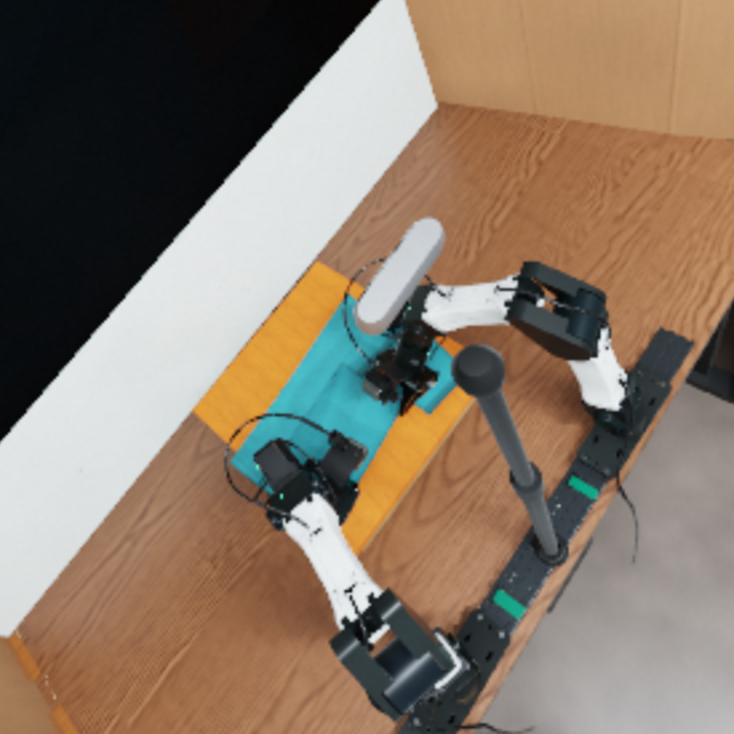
Check: the spot at pixel (473, 9) nearer than 200cm to camera? Return a boolean.
Answer: true
Check: the board at (278, 337) nearer than 230cm to camera? Return a boolean.
Answer: true
Check: the spot at pixel (308, 644) nearer than 260cm to camera? Return a boolean.
Answer: true
Check: the spot at pixel (356, 142) nearer than 300cm to camera? Return a boolean.
Answer: true
Check: the spot at pixel (484, 94) nearer than 360cm to camera? Return a boolean.
Answer: true
Check: the spot at pixel (436, 436) nearer than 240cm to camera? Return a boolean.
Answer: true
